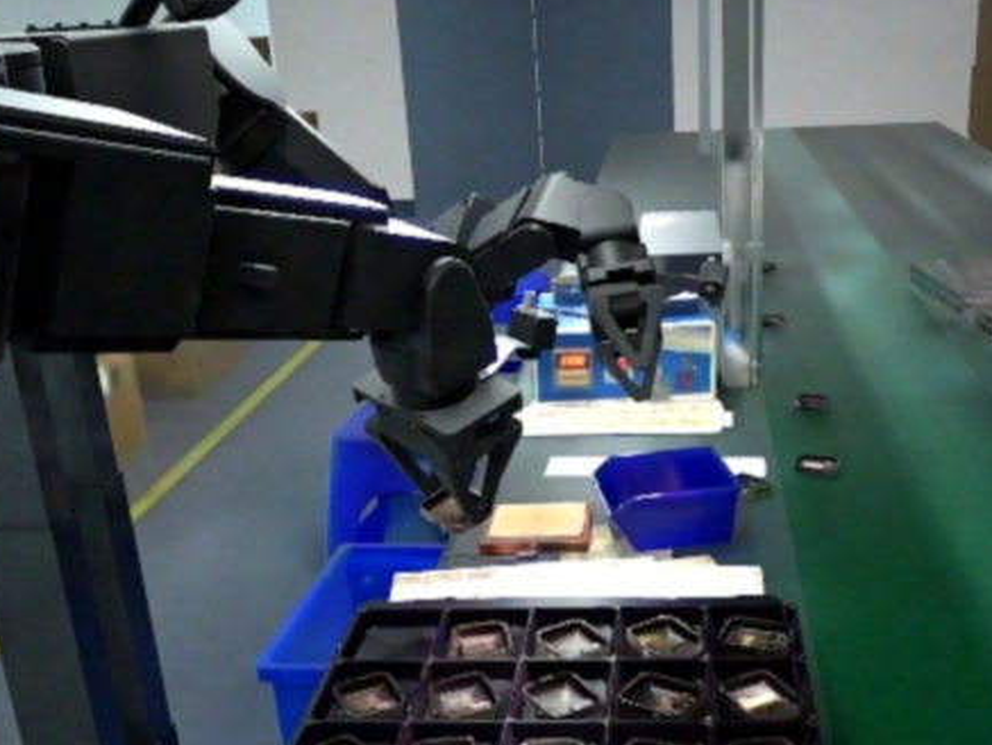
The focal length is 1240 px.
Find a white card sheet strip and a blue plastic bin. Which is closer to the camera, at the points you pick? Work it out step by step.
White card sheet strip: pixel (632, 575), depth: about 113.4 cm
Blue plastic bin: pixel (700, 484), depth: about 127.6 cm
Depths: 113.4 < 127.6
Closer: white card sheet strip
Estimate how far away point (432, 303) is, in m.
0.729
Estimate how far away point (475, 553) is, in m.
1.212
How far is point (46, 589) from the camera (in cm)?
109.2
